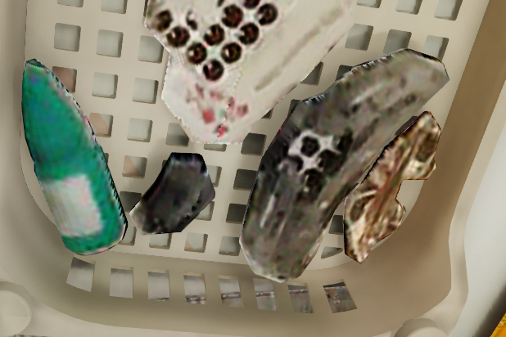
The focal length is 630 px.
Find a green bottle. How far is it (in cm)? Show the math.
Position in the image: (92, 221)
Edges: (51, 214), (117, 190)
Size in pixels = √((117 − 51)² + (214 − 190)²) = 70 px
Actual size ≈ 2.4 cm
Distance from the camera = focal length × actual size ÷ size in pixels = 630 × 2.4 ÷ 70 = 21.6 cm
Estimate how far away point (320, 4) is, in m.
0.21
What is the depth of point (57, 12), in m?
0.21
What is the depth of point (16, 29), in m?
0.20
